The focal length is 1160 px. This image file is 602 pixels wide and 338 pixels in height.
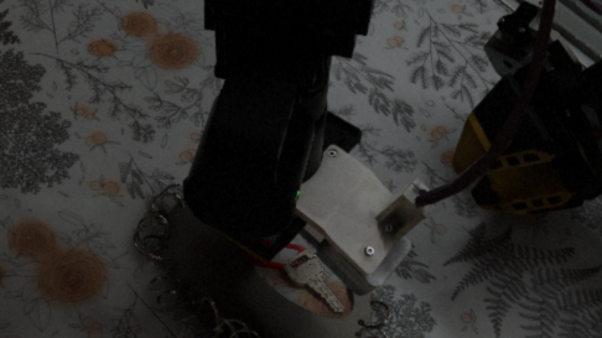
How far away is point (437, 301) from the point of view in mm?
776

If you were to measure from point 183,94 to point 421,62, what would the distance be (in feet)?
0.62

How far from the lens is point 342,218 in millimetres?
677

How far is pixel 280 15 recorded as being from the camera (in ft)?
1.87

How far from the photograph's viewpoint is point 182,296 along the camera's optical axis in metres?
0.76

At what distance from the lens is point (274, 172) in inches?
21.93

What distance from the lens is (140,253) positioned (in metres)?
0.78

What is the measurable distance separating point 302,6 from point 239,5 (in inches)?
1.27

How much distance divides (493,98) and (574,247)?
140 millimetres

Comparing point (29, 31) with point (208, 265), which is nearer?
point (208, 265)

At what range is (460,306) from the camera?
0.77 m

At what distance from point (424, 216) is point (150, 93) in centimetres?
29.0

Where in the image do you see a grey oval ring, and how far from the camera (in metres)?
(226, 265), 0.777 metres

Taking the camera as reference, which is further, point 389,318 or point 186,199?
point 389,318

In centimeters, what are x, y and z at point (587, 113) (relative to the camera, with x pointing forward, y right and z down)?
(70.9, 17.5, -3.4)

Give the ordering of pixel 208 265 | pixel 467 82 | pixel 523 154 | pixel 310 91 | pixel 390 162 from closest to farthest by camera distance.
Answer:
pixel 310 91
pixel 523 154
pixel 208 265
pixel 390 162
pixel 467 82

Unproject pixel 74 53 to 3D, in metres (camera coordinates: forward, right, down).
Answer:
(0.900, -0.176, -0.090)

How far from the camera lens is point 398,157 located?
33.57 inches
